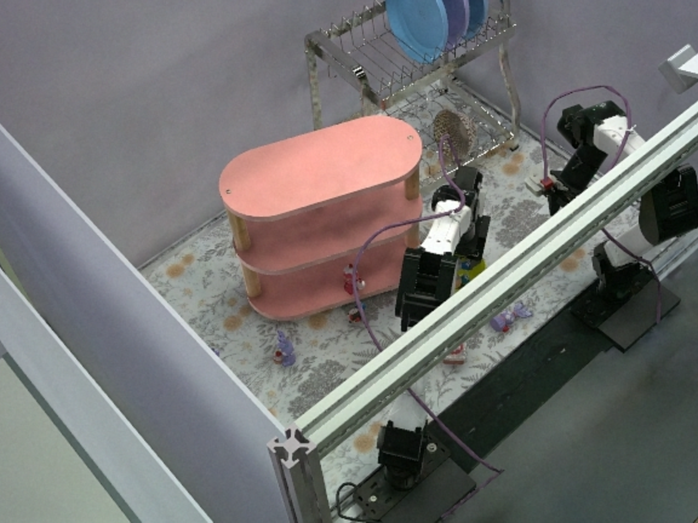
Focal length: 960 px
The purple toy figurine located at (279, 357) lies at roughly 7 feet from the camera.
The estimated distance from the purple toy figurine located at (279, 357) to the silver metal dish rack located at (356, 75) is 2 feet.
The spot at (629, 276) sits 6 feet from the camera.
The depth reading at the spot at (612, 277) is 6 feet.
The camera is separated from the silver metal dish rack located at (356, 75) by 6 feet.
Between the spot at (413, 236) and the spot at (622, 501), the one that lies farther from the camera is the spot at (413, 236).
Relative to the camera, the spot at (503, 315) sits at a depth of 7 feet.
